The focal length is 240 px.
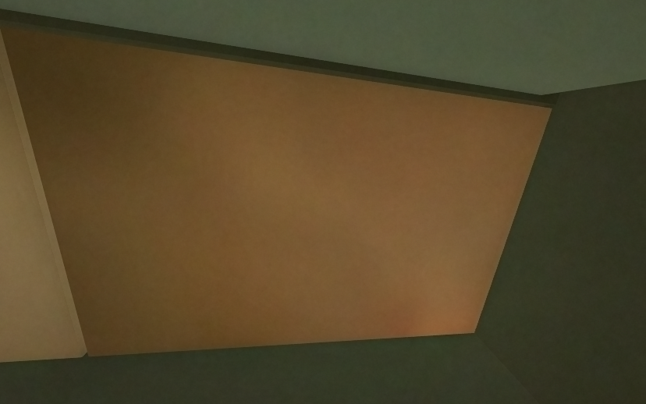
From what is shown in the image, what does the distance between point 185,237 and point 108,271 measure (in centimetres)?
7.4

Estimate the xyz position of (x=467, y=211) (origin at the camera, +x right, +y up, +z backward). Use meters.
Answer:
(0.157, -0.012, -0.247)

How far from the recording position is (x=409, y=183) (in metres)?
0.229

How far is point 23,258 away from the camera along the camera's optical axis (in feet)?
0.666

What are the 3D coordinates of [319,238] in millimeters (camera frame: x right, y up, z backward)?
(-2, -37, -233)

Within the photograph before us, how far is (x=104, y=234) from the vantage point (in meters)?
0.206

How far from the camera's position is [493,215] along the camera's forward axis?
0.253 m

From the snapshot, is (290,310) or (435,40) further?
(290,310)

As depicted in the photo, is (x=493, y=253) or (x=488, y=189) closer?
(x=488, y=189)

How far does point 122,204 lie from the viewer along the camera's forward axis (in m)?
0.201

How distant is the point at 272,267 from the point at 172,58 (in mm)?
188

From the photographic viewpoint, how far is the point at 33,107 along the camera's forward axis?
0.176 meters

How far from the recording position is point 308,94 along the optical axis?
19.6cm

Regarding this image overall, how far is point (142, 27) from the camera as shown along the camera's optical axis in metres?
0.164

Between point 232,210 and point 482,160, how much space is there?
247mm

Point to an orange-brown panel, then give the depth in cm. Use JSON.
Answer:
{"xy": [308, 198], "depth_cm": 22.0}

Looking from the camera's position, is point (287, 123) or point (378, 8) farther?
point (287, 123)

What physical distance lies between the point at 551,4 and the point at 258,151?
18.4 cm
